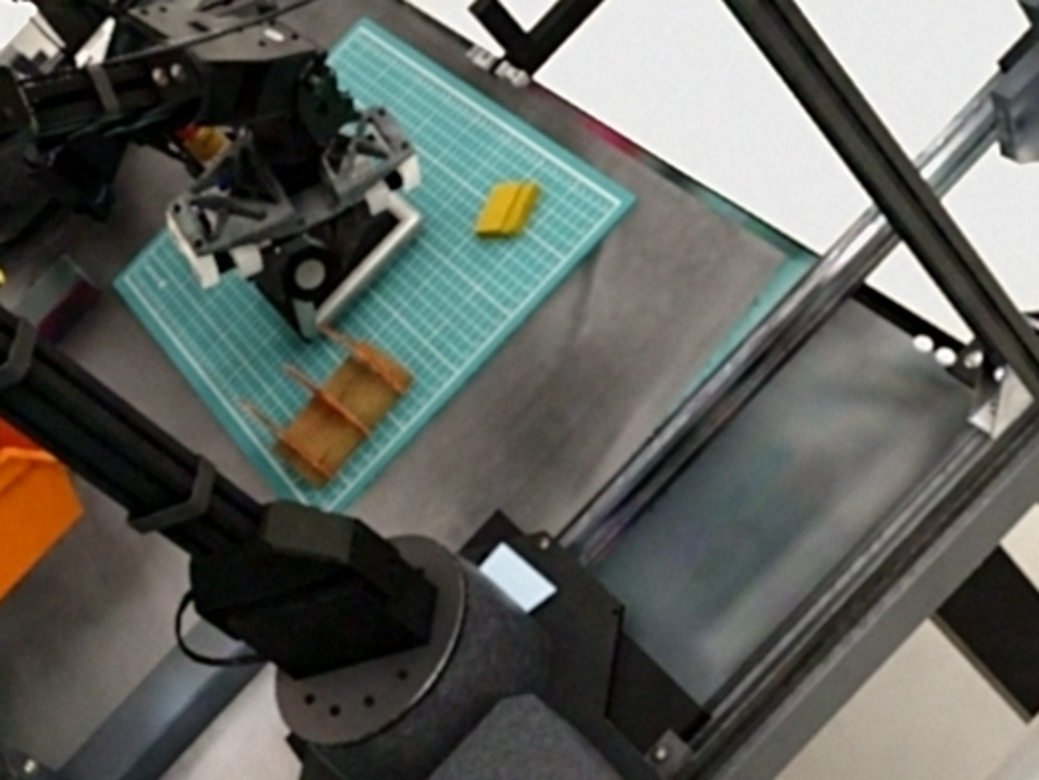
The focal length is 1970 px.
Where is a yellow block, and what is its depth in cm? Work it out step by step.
Position in the image: (506, 205)
Edge pixels: (493, 238), (521, 183)
Size in the image = √((521 - 493)² + (238 - 183)²) = 62 px
True size ≈ 4.2 cm
Depth = focal length · true size / size in the image = 1970 · 4.2 / 62 = 133.5 cm
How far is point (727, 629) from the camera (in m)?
1.012
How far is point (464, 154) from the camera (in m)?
1.405
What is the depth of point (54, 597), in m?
1.411
